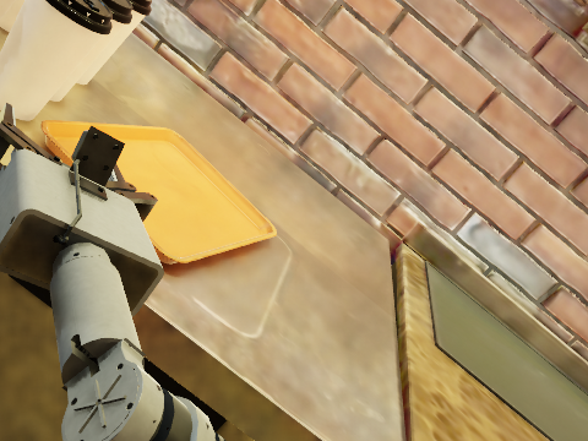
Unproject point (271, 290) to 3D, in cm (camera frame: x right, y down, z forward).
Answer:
(-2.7, 8.4, 85.6)

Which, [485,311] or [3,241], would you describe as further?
[485,311]

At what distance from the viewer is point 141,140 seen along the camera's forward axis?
0.946 metres

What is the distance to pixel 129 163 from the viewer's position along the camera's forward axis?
0.862 metres

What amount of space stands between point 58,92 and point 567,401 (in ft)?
3.423

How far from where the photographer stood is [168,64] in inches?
53.66

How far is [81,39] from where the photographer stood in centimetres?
72.5

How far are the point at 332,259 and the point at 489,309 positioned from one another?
52.4 cm

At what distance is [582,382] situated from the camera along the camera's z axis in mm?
1500

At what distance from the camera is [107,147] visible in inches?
19.39

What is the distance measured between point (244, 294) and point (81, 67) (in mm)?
332

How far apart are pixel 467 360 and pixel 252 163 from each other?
472 millimetres

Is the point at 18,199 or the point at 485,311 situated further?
the point at 485,311

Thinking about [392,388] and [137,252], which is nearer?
[137,252]

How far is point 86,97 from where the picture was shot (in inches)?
37.16

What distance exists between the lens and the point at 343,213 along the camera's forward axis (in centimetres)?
136.3

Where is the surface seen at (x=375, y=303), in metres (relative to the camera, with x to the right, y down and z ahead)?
(0.121, 0.123, 1.078)
